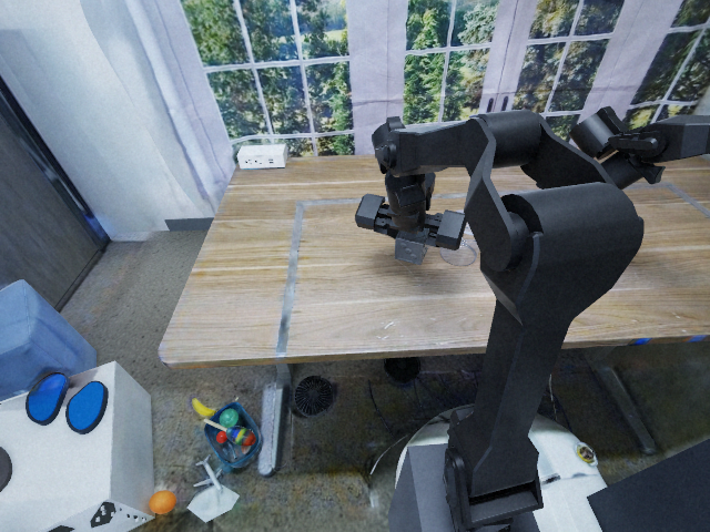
the orange oval toy near (165,500) to the floor fan near (313,403) straight line	553 mm
estimated depth of the spot at pixel (579,423)	1294 mm
spatial distance the floor basket near (230,420) to the spot at pixel (641,518)	1187 mm
